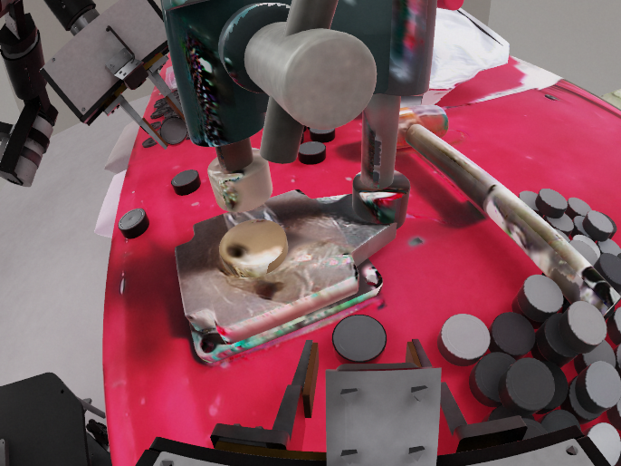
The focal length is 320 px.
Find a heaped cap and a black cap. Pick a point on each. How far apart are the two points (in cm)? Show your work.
Heaped cap: at (527, 389), depth ≈ 14.7 cm
Black cap: at (349, 343), depth ≈ 18.9 cm
Difference in the image plane ≈ 10.4 cm
Depth difference = 18.9 − 14.7 = 4.2 cm
Distance = √(difference in the image plane² + depth difference²) = √(10.4² + 4.2²) = 11.2 cm
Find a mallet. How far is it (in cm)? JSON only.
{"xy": [431, 125], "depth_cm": 36.0}
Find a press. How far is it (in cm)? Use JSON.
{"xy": [227, 47], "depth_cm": 9.6}
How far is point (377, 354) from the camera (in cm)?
18.4
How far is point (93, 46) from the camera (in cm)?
20.3
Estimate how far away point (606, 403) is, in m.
0.131
